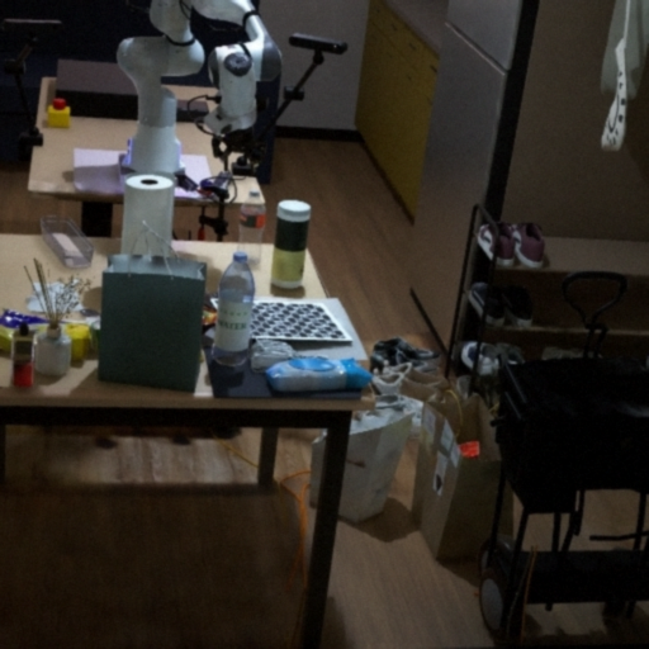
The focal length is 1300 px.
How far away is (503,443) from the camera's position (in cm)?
317.3

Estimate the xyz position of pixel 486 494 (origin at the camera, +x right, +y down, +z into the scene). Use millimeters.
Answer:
(445, 469, 3568)

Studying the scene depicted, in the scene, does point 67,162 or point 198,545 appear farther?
point 67,162

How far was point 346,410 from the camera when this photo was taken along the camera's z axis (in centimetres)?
287.4

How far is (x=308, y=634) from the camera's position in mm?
3161

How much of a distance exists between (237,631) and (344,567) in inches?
16.67

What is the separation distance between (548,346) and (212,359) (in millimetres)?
2009

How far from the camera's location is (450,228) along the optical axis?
15.631 feet

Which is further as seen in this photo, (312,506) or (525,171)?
(525,171)

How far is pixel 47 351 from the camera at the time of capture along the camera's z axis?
277.7cm

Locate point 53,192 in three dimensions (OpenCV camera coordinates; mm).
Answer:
(-772, -378, 3701)

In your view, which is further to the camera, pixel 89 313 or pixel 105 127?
pixel 105 127

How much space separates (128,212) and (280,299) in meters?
0.45

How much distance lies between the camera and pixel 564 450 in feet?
10.01

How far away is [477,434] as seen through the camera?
3.86 m

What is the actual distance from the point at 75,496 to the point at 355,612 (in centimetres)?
91.2

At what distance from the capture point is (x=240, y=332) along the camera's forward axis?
2889 mm
